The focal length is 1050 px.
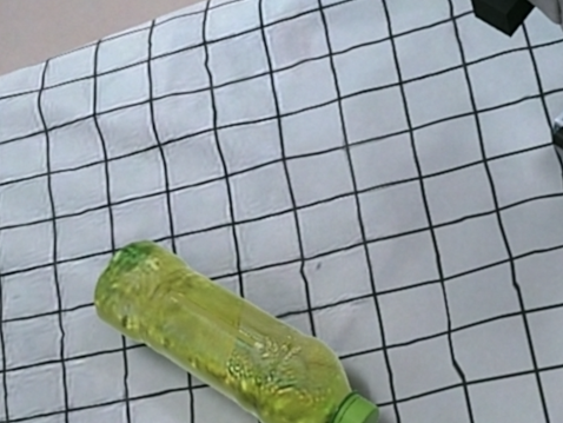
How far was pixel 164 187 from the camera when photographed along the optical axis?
79.7 cm

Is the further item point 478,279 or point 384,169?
point 384,169

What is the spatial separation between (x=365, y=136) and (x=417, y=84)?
5.4cm

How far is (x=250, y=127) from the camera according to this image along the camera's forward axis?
0.786m

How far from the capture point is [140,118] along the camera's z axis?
813 mm

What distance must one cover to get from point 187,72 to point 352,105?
5.47 inches

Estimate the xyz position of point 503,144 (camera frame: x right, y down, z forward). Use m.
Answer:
(0.154, -0.047, 0.722)

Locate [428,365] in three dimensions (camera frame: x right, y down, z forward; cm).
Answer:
(9.7, 10.3, 68.8)

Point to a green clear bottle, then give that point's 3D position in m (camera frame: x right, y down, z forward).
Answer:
[309, 383], at (0.017, 0.107, 0.646)

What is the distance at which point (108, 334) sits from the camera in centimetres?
76.7

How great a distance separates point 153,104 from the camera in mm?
814

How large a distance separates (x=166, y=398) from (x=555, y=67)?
1.176ft

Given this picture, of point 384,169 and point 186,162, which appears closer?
point 384,169

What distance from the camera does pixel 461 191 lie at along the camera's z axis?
72.3cm

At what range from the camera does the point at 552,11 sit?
20.40 inches

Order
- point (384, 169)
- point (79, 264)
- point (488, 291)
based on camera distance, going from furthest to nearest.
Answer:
point (79, 264) → point (384, 169) → point (488, 291)

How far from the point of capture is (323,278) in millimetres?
732

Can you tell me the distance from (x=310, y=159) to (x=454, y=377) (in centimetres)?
19.2
